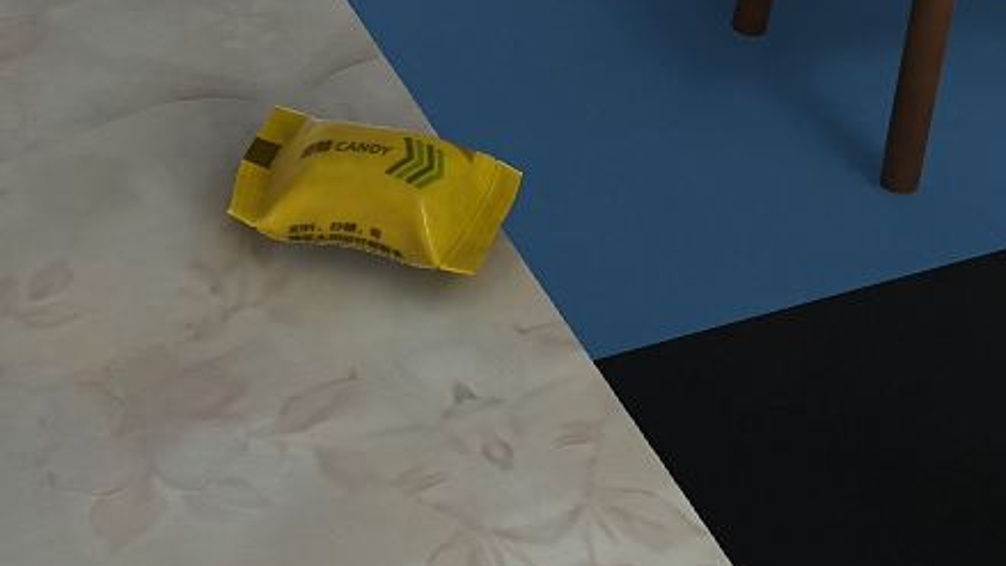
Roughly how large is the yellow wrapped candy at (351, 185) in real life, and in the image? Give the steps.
Actual span ≈ 4.7 cm
Endpoints: (240, 164), (506, 216)
Apparent span = √((506 − 240)² + (216 − 164)²) = 271 px
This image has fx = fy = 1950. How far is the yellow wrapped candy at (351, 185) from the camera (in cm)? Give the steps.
Distance from the camera = focal length × actual span / apparent span = 1950 × 4.7 / 271 = 33.8 cm
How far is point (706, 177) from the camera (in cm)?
135.4
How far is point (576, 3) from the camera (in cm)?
152.3
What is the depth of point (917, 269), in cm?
128.4
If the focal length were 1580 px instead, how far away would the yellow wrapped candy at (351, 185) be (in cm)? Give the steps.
Distance from the camera = focal length × actual span / apparent span = 1580 × 4.7 / 271 = 27.4 cm
